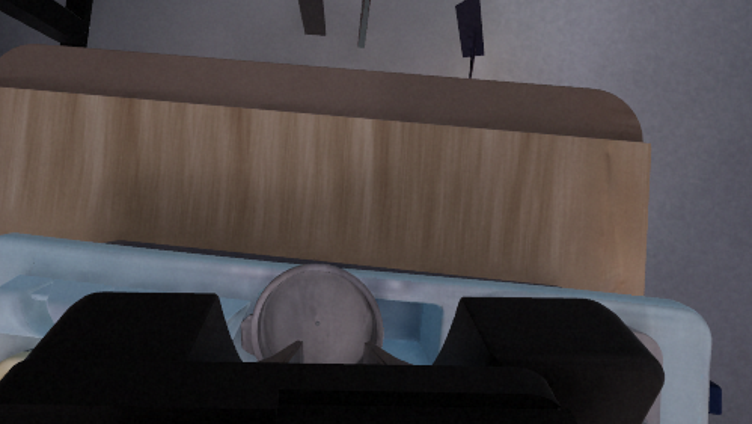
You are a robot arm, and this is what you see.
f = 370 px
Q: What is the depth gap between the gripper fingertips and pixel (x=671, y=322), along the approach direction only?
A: 3.6 centimeters
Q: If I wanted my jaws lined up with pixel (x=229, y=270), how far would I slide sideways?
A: 5.6 centimeters left
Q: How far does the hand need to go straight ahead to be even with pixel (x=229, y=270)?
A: 5.0 centimeters
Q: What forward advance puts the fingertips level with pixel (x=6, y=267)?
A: 5.2 centimeters
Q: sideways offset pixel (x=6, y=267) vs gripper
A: 17.9 centimeters left
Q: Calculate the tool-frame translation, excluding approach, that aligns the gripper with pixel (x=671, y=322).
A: 17.1 centimeters right / 1.8 centimeters down
